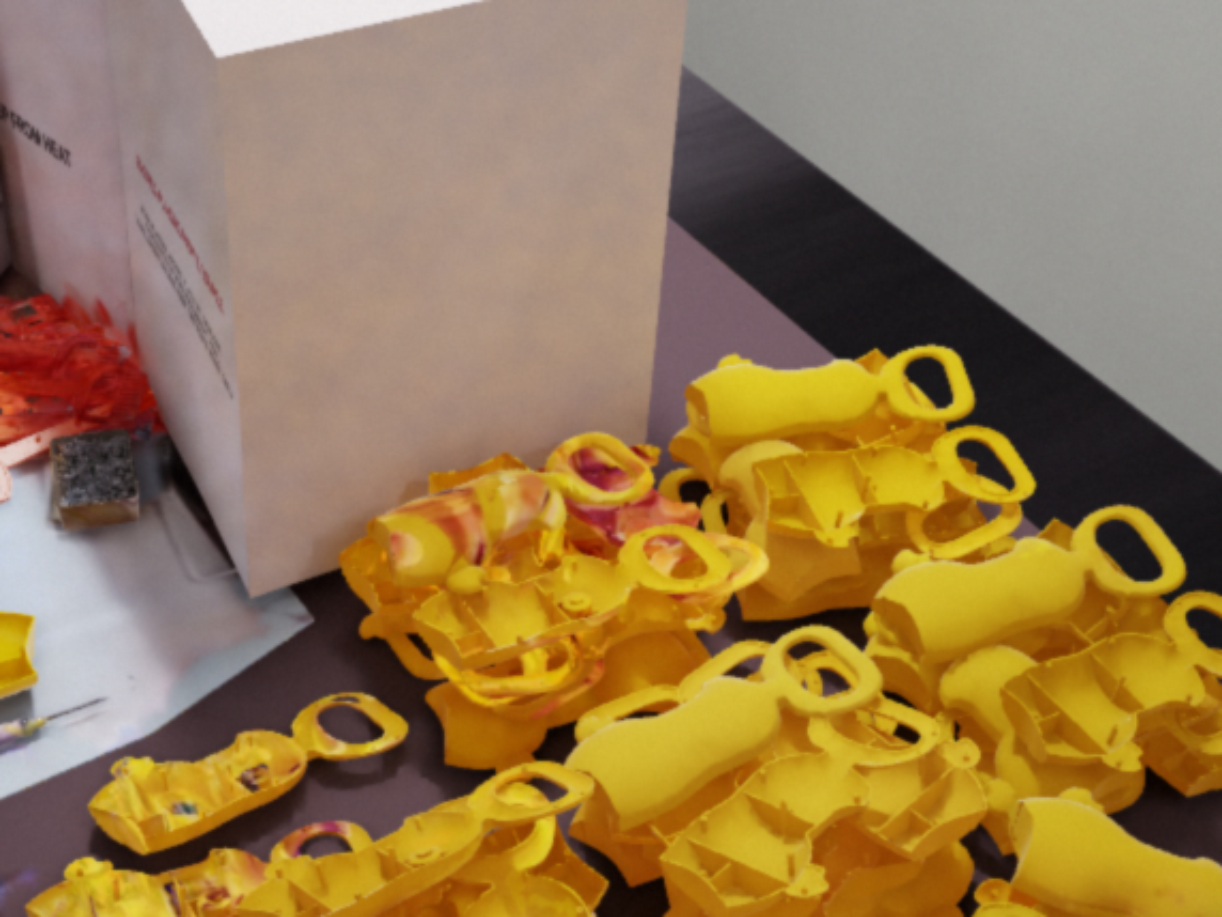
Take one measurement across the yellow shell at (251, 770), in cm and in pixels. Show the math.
Physical size ≈ 22.6 cm
Opposite edges: (94, 818), (407, 724)
Apparent size = sqrt((407 - 94)^2 + (818 - 724)^2) = 327 px
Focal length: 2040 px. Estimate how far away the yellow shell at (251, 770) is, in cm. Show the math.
Depth = focal length * physical size / apparent size = 2040 * 22.6 / 327 = 141.0 cm
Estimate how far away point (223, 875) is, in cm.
136.3
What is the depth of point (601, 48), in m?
1.41
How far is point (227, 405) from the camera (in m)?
1.47
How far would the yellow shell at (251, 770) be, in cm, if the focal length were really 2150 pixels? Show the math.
Depth = focal length * physical size / apparent size = 2150 * 22.6 / 327 = 148.6 cm
